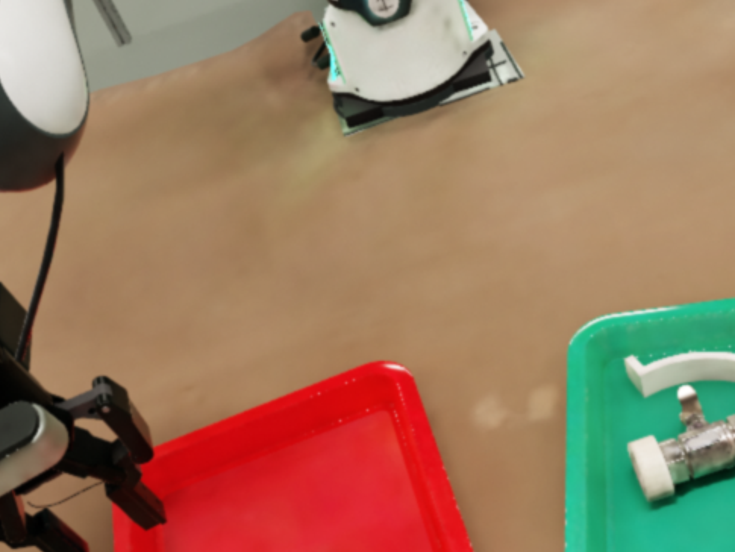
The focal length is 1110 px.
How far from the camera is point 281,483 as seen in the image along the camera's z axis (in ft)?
2.93

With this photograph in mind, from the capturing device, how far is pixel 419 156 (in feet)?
3.82

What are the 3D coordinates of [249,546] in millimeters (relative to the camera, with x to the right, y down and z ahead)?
(-92, 212, 856)

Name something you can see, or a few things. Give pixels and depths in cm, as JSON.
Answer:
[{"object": "silver valve", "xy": [658, 460], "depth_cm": 74.3}, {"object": "large white pipe clamp", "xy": [687, 367], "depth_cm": 82.3}]

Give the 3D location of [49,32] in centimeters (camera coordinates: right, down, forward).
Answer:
(-15.4, -11.7, 55.2)

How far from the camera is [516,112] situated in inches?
45.92

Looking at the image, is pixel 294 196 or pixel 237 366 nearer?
pixel 237 366

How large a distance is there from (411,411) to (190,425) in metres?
0.23

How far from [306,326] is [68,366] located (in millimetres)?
252

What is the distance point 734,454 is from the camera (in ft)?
2.44

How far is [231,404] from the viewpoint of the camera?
3.233ft

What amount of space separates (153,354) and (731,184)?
559 mm

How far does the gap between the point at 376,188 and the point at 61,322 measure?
35.4 centimetres

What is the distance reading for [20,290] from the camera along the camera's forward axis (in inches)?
48.12

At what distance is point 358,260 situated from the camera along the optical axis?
1074mm

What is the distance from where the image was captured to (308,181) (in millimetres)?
1197

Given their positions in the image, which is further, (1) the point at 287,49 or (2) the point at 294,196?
(1) the point at 287,49
